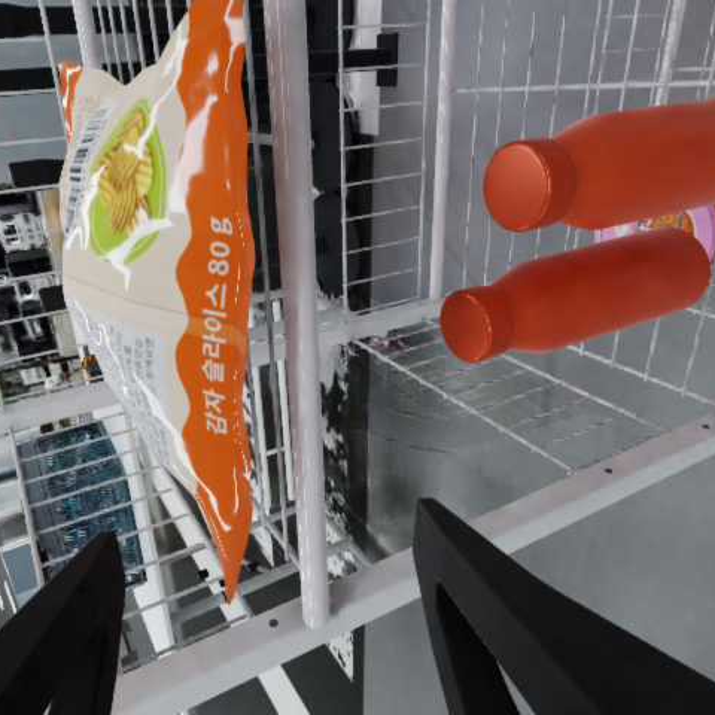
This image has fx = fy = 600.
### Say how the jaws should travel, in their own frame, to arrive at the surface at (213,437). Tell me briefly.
It's 15mm to the left, 24mm down and 67mm forward.

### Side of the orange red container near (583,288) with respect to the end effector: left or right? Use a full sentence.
The orange red container near (583,288) lies to the gripper's right.

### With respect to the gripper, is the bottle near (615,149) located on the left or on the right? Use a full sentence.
Horizontally, the bottle near (615,149) is offset from the gripper to the right.

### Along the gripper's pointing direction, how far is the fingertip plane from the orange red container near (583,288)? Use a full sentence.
Along the tool axis, the orange red container near (583,288) sits beyond the tool tip by 180mm.

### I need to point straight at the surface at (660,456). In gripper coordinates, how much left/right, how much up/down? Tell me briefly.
The gripper should go 207mm to the right and 109mm down.

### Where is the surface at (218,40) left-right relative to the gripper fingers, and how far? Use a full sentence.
Relative to the jaws, the side-to-side position of the surface at (218,40) is 8mm to the left.

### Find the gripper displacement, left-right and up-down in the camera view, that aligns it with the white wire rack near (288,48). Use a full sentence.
The horizontal and vertical correction to target the white wire rack near (288,48) is 8mm to the right and 81mm up.

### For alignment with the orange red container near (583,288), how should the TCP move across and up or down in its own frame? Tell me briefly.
It's 157mm to the right and 24mm down.

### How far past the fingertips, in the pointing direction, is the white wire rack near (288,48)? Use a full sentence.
Along the tool axis, the white wire rack near (288,48) sits beyond the tool tip by 79mm.

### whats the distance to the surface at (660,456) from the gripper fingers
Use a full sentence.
Distance from the claw tips to the surface at (660,456) is estimated at 281mm.

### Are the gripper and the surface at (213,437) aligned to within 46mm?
yes

